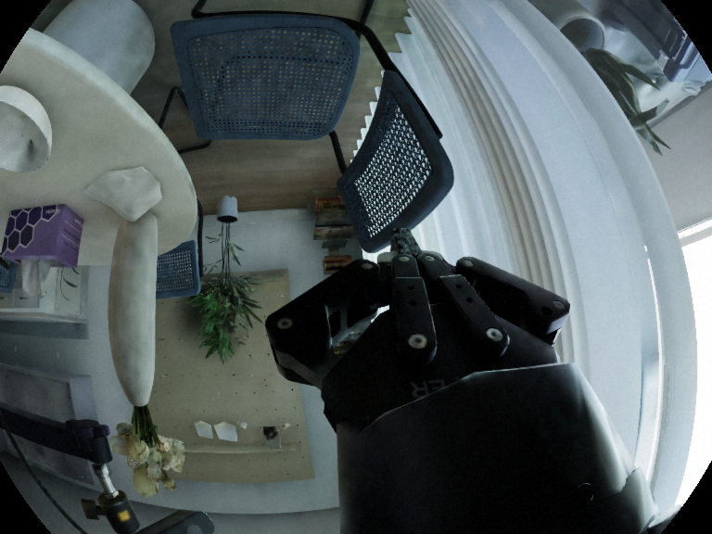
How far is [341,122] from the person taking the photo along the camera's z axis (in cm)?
139.9

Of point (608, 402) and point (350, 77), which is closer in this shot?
point (608, 402)

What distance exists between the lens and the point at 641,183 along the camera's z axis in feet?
0.833

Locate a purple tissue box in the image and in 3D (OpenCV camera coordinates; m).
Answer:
(42,230), at (-0.729, -0.085, 0.345)

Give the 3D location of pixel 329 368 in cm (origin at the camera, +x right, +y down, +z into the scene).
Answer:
(-0.9, 3.3, 8.6)

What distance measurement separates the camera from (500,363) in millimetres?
76

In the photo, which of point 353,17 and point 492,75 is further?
point 353,17

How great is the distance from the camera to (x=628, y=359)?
0.767 ft

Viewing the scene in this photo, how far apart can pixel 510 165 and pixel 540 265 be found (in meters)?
0.186

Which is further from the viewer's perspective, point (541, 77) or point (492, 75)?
point (492, 75)

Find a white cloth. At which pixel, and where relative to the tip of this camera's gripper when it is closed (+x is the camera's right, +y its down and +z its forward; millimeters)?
(130, 203), offset (-492, -115, 257)

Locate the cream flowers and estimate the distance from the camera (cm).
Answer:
[131, 440], 35.7 cm

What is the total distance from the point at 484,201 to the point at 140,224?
778 mm

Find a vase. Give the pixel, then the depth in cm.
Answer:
[130,311], 43.4 cm

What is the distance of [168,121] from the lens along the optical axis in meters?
1.086

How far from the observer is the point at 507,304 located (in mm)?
119

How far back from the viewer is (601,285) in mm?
270

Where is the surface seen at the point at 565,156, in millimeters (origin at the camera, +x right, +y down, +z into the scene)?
(311, -164, 308)

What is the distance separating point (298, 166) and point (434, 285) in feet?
6.043

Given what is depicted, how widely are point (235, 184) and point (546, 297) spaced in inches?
82.31

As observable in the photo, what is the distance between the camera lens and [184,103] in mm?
1007

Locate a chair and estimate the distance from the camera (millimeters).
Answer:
(441, 179), 405 millimeters
